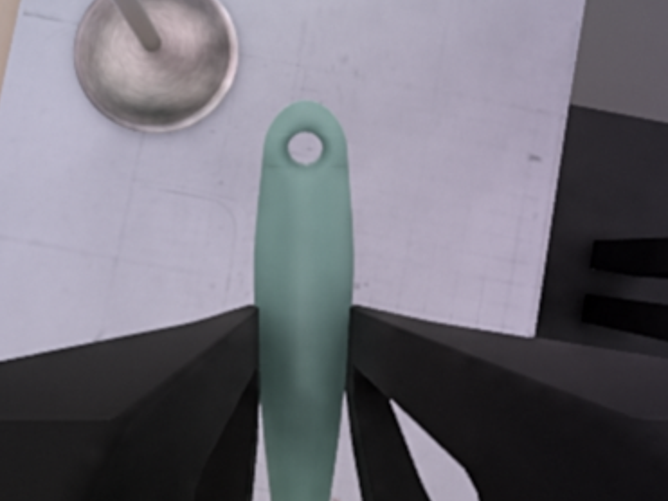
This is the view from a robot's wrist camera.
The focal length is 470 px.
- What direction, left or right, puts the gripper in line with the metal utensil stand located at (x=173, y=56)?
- left
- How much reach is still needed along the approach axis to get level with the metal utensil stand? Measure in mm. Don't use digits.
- three hundred forty-four millimetres
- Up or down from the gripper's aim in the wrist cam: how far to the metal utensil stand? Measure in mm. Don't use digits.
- seventy-five millimetres up
